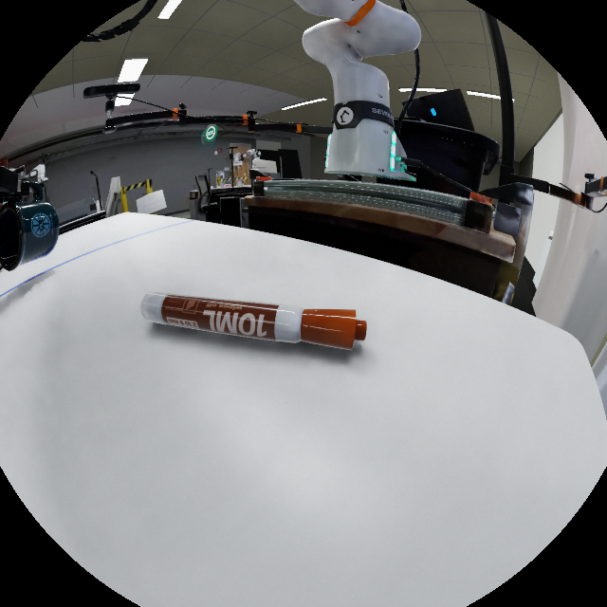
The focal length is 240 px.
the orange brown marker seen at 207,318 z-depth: 0.11 metres
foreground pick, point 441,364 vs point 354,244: point 441,364
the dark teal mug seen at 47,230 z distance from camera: 0.20 metres
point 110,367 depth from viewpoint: 0.09 metres
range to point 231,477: 0.05 metres
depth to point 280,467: 0.06 metres
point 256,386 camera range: 0.09 metres
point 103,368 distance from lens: 0.09 metres
